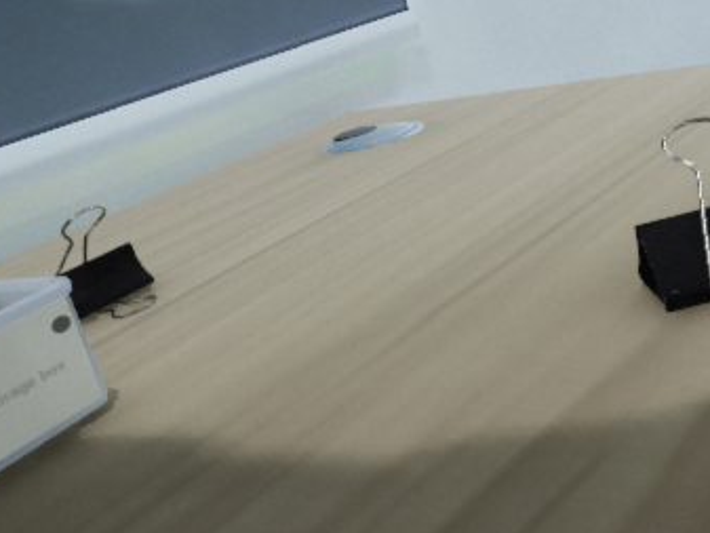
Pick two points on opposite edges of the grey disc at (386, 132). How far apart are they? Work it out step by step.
Physical size ≈ 6.1 cm
Edges: (329, 144), (423, 125)
Size in the image = √((423 − 329)² + (144 − 125)²) = 96 px
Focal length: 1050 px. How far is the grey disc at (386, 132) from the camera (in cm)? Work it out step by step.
Depth = focal length × physical size / size in the image = 1050 × 6.1 / 96 = 66.7 cm
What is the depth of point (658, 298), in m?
0.295
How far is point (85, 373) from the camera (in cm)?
31.0
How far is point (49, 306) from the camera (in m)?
0.299
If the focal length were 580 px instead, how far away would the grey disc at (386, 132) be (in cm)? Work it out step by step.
Depth = focal length × physical size / size in the image = 580 × 6.1 / 96 = 36.9 cm
